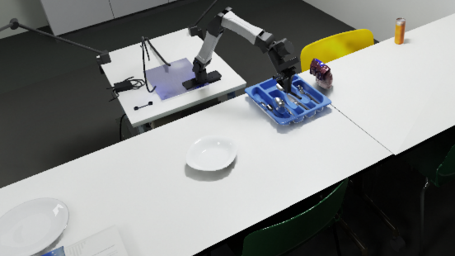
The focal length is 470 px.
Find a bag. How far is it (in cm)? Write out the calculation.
Location: (320, 73)
Opposite edges: (310, 63), (332, 84)
Size in pixels = √((332 - 310)² + (84 - 63)²) = 30 px
Actual size ≈ 14.8 cm
Depth = focal length × actual size / size in pixels = 470 × 14.8 / 30 = 231.9 cm
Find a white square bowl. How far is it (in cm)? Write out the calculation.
Location: (213, 146)
Opposite edges: (186, 153), (236, 153)
Size in pixels = 236 - 186 = 50 px
Actual size ≈ 21.1 cm
Depth = focal length × actual size / size in pixels = 470 × 21.1 / 50 = 198.3 cm
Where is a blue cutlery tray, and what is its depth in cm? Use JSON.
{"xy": [264, 92], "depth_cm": 225.6}
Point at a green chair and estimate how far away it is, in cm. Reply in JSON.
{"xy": [262, 238], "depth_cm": 163.4}
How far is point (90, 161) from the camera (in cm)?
201.4
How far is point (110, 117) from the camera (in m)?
3.55
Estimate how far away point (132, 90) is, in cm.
240.9
